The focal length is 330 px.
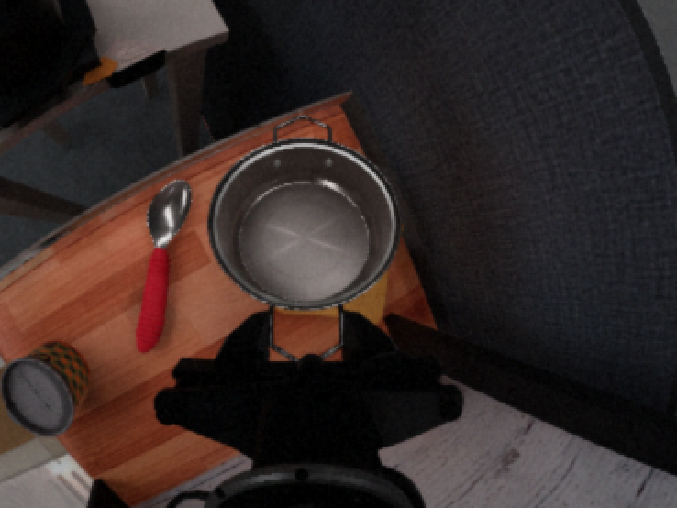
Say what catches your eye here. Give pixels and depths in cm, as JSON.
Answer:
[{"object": "metal pot", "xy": [305, 206], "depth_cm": 20.5}, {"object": "spoon", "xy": [175, 204], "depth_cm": 24.8}]

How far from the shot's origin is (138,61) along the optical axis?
0.216 metres

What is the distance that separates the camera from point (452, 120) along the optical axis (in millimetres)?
222

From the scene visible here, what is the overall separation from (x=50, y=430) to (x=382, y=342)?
0.256 m

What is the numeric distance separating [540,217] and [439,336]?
4.92 inches

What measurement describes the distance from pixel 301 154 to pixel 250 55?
35.7 cm

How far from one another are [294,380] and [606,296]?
0.208m

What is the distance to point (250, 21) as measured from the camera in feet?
1.220

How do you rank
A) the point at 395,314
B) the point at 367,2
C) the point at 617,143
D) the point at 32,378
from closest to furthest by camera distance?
the point at 617,143 → the point at 32,378 → the point at 367,2 → the point at 395,314

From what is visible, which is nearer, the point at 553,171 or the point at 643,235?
the point at 643,235

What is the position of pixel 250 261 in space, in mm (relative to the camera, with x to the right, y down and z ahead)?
(-51, 4, 188)

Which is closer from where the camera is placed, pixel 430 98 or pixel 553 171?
pixel 553 171

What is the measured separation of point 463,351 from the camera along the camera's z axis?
0.233 meters

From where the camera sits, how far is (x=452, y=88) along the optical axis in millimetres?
206

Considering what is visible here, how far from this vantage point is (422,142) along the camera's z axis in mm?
261

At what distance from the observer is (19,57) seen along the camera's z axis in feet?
0.428

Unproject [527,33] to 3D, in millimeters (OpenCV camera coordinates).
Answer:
(109, -120, 137)

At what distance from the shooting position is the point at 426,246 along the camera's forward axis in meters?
0.332
